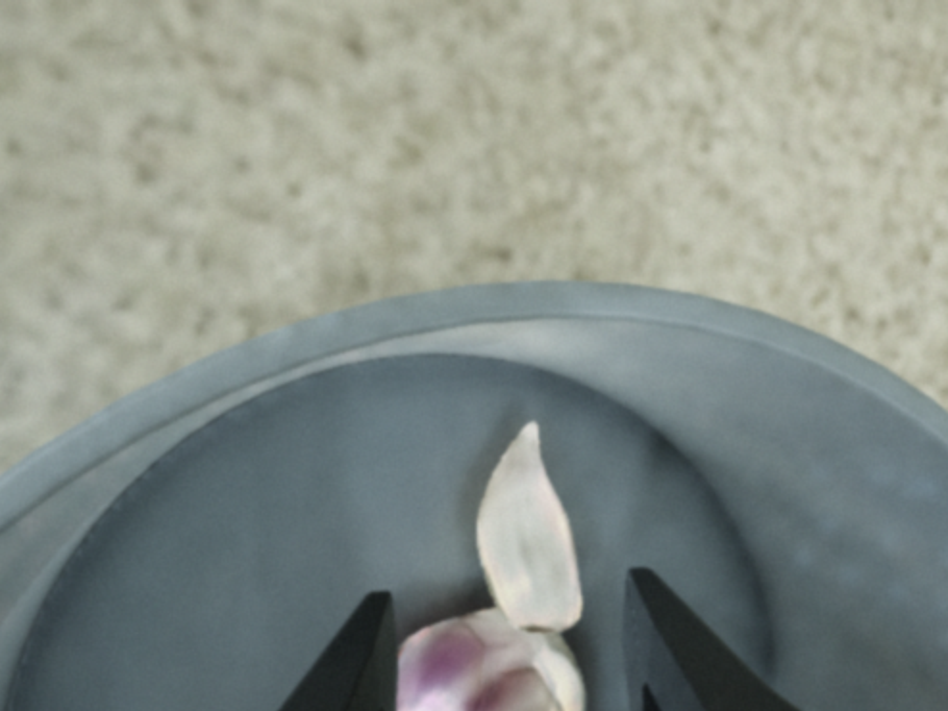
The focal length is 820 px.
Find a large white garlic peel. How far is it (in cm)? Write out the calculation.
Position in the image: (510, 510)
Edges: (506, 449), (543, 633)
Apparent span = sqrt((543 - 506)**2 + (633 - 449)**2) = 188 px
Physical span ~ 3.6 cm
Depth = focal length * physical span / apparent span = 820 * 3.6 / 188 = 15.7 cm
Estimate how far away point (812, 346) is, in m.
0.092
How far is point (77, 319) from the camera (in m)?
0.147
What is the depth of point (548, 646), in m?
0.165
